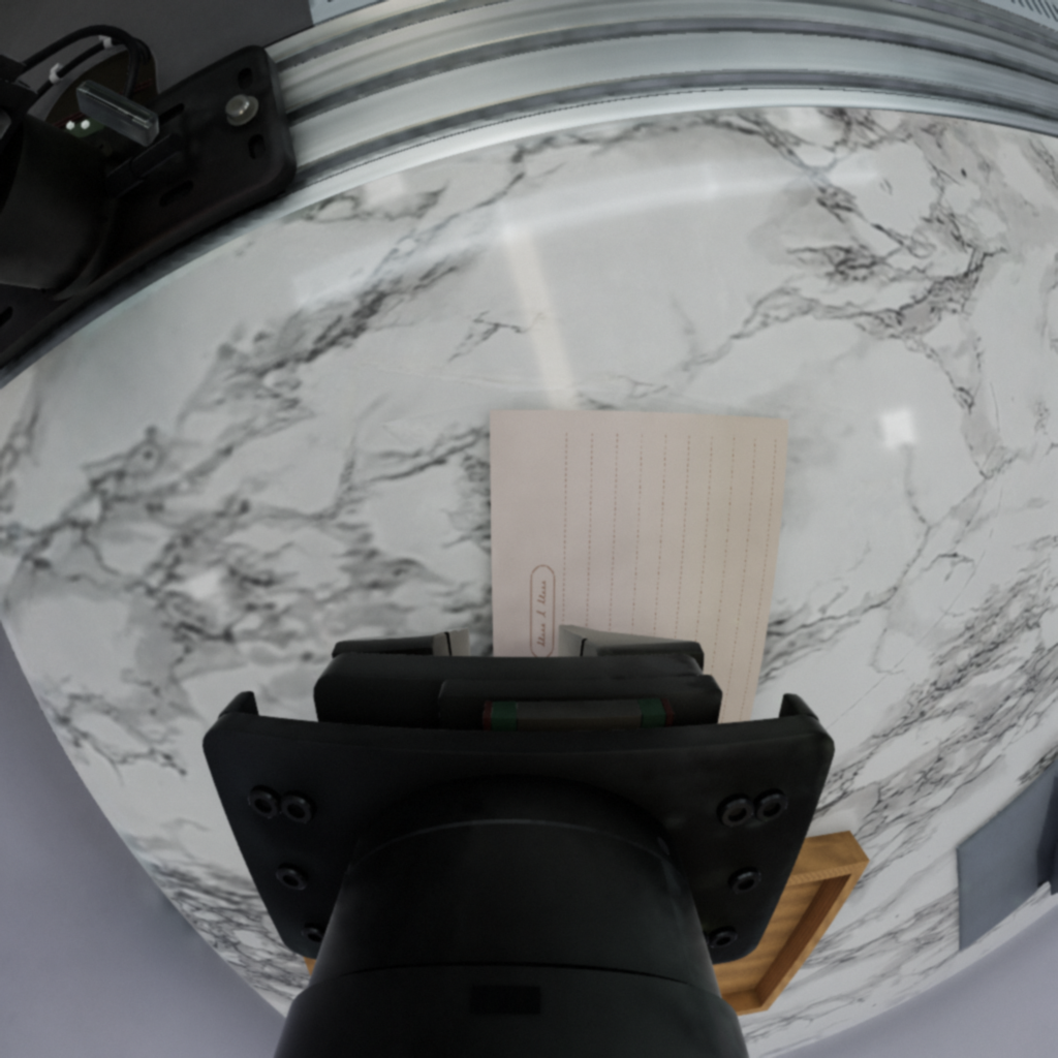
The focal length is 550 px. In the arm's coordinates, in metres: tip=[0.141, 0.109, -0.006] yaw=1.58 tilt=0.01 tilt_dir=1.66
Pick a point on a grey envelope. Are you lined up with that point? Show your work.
Grey envelope: at (1006, 846)
Spot straight below the gripper: (522, 627)
Error right in the picture ≈ 0.349 m
Error up in the picture ≈ -0.203 m
Picture right, in the arm's axes = (cos(yaw), sin(yaw)) = (cos(1.58), sin(1.58)) = (-0.009, 1.000)
Picture up, in the arm's axes = (-sin(yaw), cos(yaw)) = (-1.000, -0.009)
Move = error right · picture right + error up · picture up = 0.349 · (-0.009, 1.000) + (-0.203) · (-1.000, -0.009) = (0.200, 0.351) m
New position = tip + move = (0.141, 0.109) + (0.200, 0.351) = (0.341, 0.460) m
Distance to move = √(0.200² + 0.351²) = 0.404 m
Lined up (within 0.02 m)? 0.404 ≥ 0.02, so no
